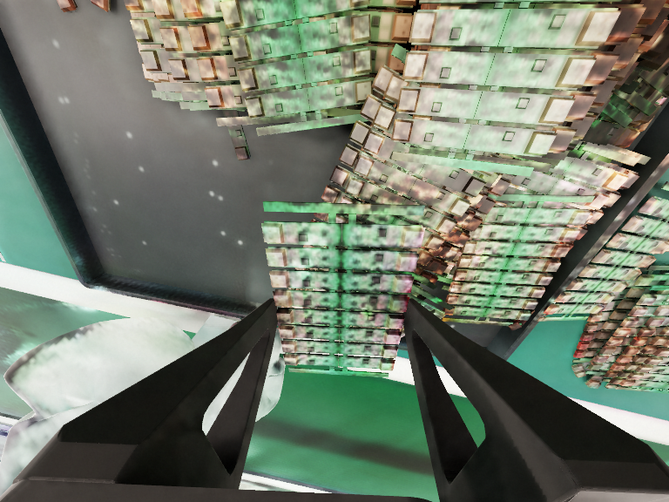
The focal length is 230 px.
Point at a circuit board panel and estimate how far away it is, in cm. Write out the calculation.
Location: (323, 97)
Endpoints: (238, 68), (371, 64)
Size in the image = √((371 - 238)² + (68 - 64)²) = 133 px
Actual size ≈ 6.5 cm
Distance from the camera = focal length × actual size / size in the image = 230 × 6.5 / 133 = 11.2 cm
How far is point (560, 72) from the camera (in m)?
0.085
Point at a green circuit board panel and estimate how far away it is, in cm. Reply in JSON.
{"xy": [396, 239], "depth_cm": 9.3}
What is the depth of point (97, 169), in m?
0.179
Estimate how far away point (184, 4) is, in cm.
10.3
